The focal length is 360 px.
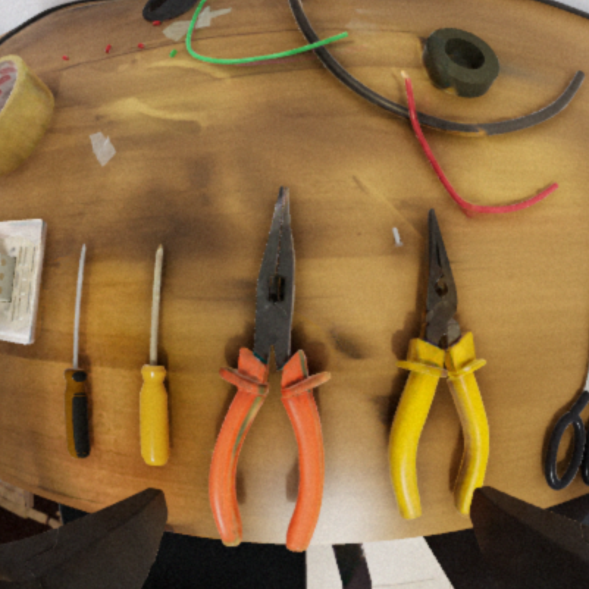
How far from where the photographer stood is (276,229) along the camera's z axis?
0.198m

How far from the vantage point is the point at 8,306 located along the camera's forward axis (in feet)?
0.665

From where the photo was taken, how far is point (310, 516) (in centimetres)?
15.8

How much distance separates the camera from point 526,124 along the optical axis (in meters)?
0.199

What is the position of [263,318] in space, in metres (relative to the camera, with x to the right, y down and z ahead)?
(-0.016, 0.012, 0.187)

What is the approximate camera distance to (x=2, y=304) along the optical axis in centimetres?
20.3

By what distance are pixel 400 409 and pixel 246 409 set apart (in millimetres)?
78

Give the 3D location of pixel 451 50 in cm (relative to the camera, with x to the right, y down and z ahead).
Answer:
(11.8, -18.3, 21.2)

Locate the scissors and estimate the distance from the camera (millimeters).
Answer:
[588,392], 176 millimeters

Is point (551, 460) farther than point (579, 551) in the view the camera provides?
Yes

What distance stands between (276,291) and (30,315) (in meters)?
0.171

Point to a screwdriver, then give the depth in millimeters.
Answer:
(150, 409), 181 millimeters

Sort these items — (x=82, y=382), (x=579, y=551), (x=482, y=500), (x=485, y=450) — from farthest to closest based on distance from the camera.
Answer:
(x=82, y=382)
(x=485, y=450)
(x=482, y=500)
(x=579, y=551)

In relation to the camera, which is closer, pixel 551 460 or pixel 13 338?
pixel 551 460

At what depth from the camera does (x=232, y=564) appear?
423mm

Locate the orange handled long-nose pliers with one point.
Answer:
(254, 387)

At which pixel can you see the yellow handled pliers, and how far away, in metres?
(404, 426), 0.170 metres

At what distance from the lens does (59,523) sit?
2.688ft

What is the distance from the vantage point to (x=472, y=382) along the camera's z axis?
0.559 feet

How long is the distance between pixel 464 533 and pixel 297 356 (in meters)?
0.273

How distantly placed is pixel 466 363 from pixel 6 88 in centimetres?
41.6
